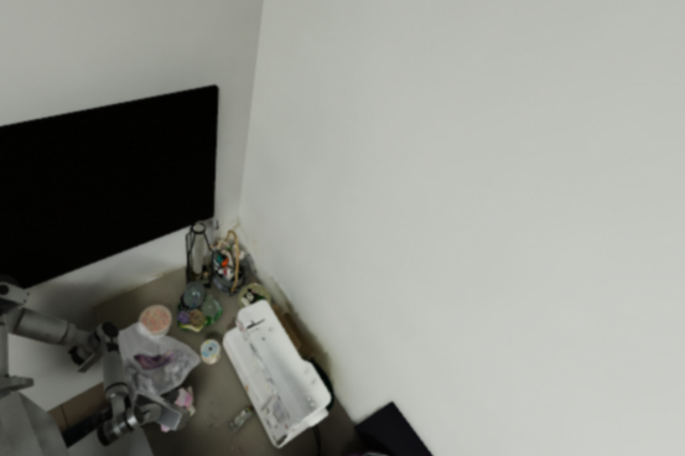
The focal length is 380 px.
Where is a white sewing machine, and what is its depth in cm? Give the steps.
Location: (285, 393)
Edges: (244, 307), (306, 428)
Apparent size = √((306 - 244)² + (428 - 307)²) = 136 px
Physical size ≈ 40.2 cm
Distance from the camera = focal length · physical size / apparent size = 380 · 40.2 / 136 = 112.3 cm
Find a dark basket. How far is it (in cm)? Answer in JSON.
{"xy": [226, 283], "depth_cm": 146.6}
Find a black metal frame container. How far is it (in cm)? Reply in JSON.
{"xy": [192, 273], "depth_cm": 146.0}
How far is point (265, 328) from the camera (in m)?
1.146
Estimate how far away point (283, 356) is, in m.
1.102
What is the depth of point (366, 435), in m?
1.224
